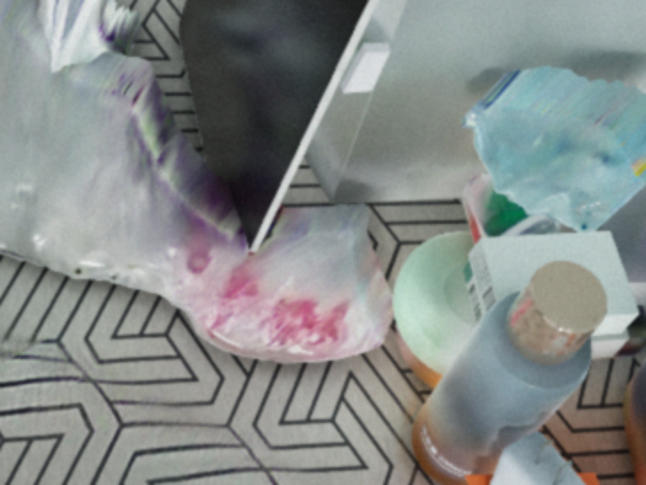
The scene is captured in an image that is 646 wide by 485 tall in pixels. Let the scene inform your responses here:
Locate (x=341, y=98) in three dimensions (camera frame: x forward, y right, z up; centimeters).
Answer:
(66.3, 1.0, 7.9)

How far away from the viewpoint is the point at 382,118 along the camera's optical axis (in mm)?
650

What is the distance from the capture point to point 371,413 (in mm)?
662

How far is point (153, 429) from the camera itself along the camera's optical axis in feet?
2.08

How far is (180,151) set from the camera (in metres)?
0.68

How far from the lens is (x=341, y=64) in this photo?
530mm

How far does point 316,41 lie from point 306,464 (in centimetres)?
22.7

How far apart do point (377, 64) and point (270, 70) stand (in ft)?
0.18

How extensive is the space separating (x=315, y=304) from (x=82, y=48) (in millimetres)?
210

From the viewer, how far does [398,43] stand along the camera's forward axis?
23.36 inches

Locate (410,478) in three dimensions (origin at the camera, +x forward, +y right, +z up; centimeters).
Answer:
(64.8, 4.7, -12.5)

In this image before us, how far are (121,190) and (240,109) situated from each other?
7.8 centimetres

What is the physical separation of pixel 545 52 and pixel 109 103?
9.68 inches

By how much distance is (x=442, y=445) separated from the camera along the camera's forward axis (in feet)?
2.02

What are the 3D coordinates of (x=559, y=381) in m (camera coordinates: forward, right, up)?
(0.536, 0.105, -0.061)

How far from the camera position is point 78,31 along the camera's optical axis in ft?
2.33

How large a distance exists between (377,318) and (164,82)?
8.17 inches

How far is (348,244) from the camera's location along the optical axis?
2.199 feet
